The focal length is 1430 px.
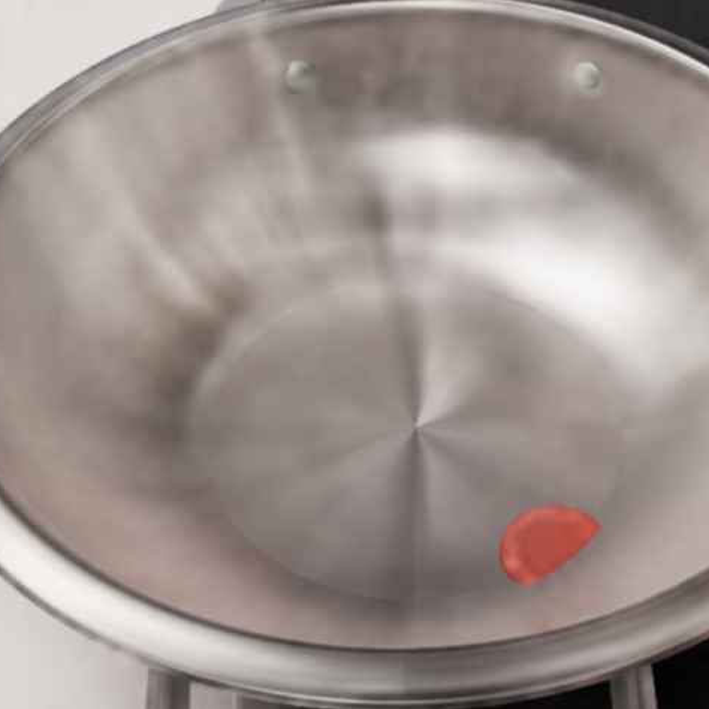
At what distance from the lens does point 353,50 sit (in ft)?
0.575

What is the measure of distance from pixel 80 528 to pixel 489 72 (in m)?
0.075

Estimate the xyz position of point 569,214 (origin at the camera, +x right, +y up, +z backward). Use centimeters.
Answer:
(2.7, 1.7, -17.5)

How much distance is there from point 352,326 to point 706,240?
0.043m

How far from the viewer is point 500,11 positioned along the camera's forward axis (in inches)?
6.69

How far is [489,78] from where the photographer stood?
0.175 meters

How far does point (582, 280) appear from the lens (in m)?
0.172

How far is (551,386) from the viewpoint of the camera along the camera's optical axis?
6.46 inches

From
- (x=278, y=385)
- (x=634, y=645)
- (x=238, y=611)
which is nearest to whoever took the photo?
(x=634, y=645)

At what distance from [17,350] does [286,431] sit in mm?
30

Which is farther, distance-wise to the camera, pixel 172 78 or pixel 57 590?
pixel 172 78

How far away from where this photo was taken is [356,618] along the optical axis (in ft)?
0.469

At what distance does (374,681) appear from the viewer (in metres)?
0.109

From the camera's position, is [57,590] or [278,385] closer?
[57,590]

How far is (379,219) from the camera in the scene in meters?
0.180

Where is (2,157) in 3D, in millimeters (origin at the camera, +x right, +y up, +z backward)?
(-38, 21, -155)
